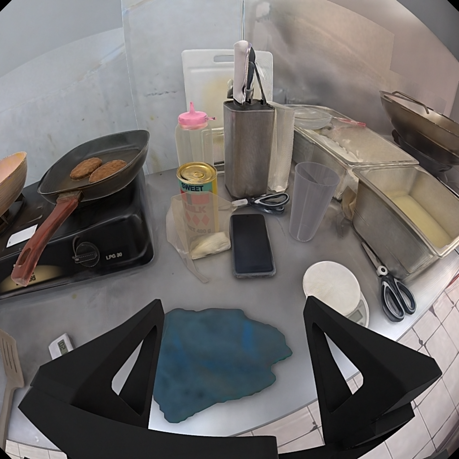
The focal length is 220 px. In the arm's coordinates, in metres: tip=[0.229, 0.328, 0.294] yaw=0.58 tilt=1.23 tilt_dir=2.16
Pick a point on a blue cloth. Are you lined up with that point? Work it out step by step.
Blue cloth: pixel (226, 365)
Spot straight below the gripper: (232, 365)
Error right in the image: about -0.008 m
Error up in the image: about 0.000 m
Image right, in the arm's axes = (cos(yaw), sin(yaw)) = (cos(0.58), sin(0.58)) = (0.836, 0.548)
Image up, in the arm's axes = (-sin(yaw), cos(yaw)) = (-0.548, 0.836)
Move = error right * image right + error up * image up = -0.008 * (0.836, 0.548) + 0.000 * (-0.548, 0.836) = (-0.007, -0.004) m
New position = tip + move = (0.229, 0.328) + (-0.007, -0.004) = (0.222, 0.324) m
Distance to move = sqrt((-0.007)^2 + (-0.004)^2) = 0.008 m
Lined up (within 0.02 m)? 0.008 < 0.02, so yes
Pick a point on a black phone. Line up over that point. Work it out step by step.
Black phone: pixel (244, 242)
Spot straight below the gripper: (232, 365)
Error right in the image: about 0.026 m
Error up in the image: about 0.237 m
Image right, in the arm's axes = (cos(yaw), sin(yaw)) = (cos(0.58), sin(0.58)) = (0.836, 0.548)
Image up, in the arm's axes = (-sin(yaw), cos(yaw)) = (-0.548, 0.836)
Move = error right * image right + error up * image up = 0.026 * (0.836, 0.548) + 0.237 * (-0.548, 0.836) = (-0.108, 0.212) m
New position = tip + move = (0.229, 0.328) + (-0.108, 0.212) = (0.121, 0.540) m
Distance to move = sqrt((-0.108)^2 + 0.212^2) = 0.238 m
Lined up before the move (within 0.02 m)? 0.238 >= 0.02, so no
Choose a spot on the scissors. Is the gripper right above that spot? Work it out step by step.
Scissors: pixel (388, 280)
Spot straight below the gripper: (232, 365)
Error right in the image: about 0.317 m
Error up in the image: about 0.126 m
Image right, in the arm's axes = (cos(yaw), sin(yaw)) = (cos(0.58), sin(0.58)) = (0.836, 0.548)
Image up, in the arm's axes = (-sin(yaw), cos(yaw)) = (-0.548, 0.836)
Move = error right * image right + error up * image up = 0.317 * (0.836, 0.548) + 0.126 * (-0.548, 0.836) = (0.196, 0.279) m
New position = tip + move = (0.229, 0.328) + (0.196, 0.279) = (0.425, 0.607) m
Distance to move = sqrt(0.196^2 + 0.279^2) = 0.341 m
Lined up (within 0.02 m)? 0.341 >= 0.02, so no
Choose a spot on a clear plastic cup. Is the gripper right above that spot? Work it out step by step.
Clear plastic cup: pixel (311, 210)
Spot straight below the gripper: (232, 365)
Error right in the image: about 0.145 m
Error up in the image: about 0.242 m
Image right, in the arm's axes = (cos(yaw), sin(yaw)) = (cos(0.58), sin(0.58)) = (0.836, 0.548)
Image up, in the arm's axes = (-sin(yaw), cos(yaw)) = (-0.548, 0.836)
Move = error right * image right + error up * image up = 0.145 * (0.836, 0.548) + 0.242 * (-0.548, 0.836) = (-0.011, 0.282) m
New position = tip + move = (0.229, 0.328) + (-0.011, 0.282) = (0.218, 0.610) m
Distance to move = sqrt((-0.011)^2 + 0.282^2) = 0.282 m
Lined up (within 0.02 m)? 0.282 >= 0.02, so no
